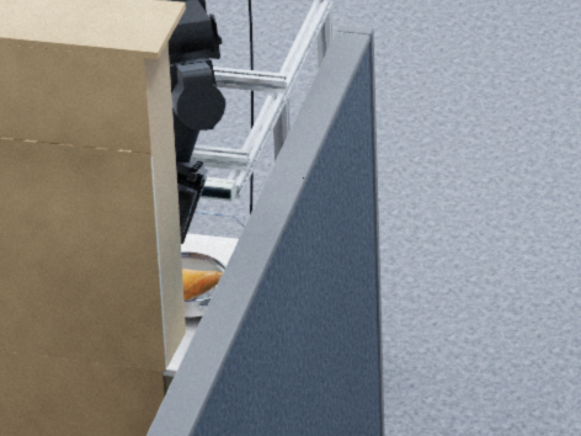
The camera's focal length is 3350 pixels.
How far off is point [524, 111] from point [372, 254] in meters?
1.39 meters

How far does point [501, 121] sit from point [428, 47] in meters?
0.27 meters

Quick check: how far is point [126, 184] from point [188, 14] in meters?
0.26 meters

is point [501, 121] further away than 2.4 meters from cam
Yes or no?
Yes

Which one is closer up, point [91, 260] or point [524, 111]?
Point [91, 260]

